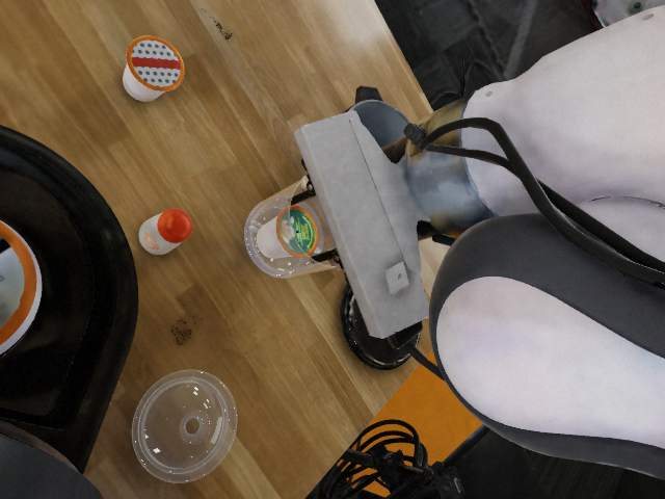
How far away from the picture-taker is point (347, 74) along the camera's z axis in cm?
66.3

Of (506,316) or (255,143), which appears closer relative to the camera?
(506,316)

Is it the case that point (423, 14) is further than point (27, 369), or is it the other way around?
point (423, 14)

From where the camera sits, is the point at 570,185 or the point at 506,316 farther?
the point at 570,185

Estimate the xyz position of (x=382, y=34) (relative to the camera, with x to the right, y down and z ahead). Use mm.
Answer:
(67, -284, 712)

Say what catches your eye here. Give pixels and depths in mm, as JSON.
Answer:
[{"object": "clear disc", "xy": [203, 412], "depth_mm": 456}, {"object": "coffee pod", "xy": [153, 73], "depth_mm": 466}, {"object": "small white bottle", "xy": [151, 232], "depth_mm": 455}, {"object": "clear container", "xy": [267, 239], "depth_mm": 497}]

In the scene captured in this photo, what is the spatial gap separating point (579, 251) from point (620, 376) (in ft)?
0.147

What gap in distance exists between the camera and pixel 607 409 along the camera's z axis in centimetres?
18.5

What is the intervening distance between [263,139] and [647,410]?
46.7cm

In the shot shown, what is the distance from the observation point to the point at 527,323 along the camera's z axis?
0.195 meters

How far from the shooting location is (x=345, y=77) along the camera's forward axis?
0.660m

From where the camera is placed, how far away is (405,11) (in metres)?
1.897

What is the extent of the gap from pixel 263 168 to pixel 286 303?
0.470 ft

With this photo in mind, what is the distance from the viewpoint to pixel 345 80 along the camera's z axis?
659mm

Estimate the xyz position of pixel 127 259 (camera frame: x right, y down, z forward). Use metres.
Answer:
(-0.077, 0.004, 0.201)

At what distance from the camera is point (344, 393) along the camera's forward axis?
0.579 metres

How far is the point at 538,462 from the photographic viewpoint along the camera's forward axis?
190.1cm

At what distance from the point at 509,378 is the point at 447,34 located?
6.679 feet
